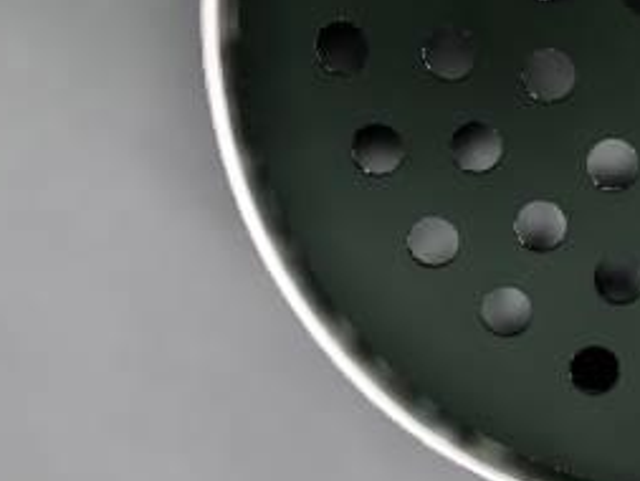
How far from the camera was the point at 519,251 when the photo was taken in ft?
0.500

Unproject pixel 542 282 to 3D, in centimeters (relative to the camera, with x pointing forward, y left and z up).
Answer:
(15.3, -1.9, -0.4)

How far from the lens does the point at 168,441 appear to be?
0.198 m

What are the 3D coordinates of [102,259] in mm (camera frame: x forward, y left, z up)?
(194, 23, -2)

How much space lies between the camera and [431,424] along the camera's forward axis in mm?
155

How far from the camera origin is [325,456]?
0.196m

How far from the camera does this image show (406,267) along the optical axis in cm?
15.4

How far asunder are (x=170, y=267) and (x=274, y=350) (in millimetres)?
14

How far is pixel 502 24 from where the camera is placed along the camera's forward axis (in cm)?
14.8

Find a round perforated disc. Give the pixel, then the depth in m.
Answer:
(314,120), 0.152 m

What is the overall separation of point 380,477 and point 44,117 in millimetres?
52

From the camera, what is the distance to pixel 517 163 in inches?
5.93

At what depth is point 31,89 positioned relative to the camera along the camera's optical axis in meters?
0.190

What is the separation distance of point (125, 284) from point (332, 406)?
1.00 inches
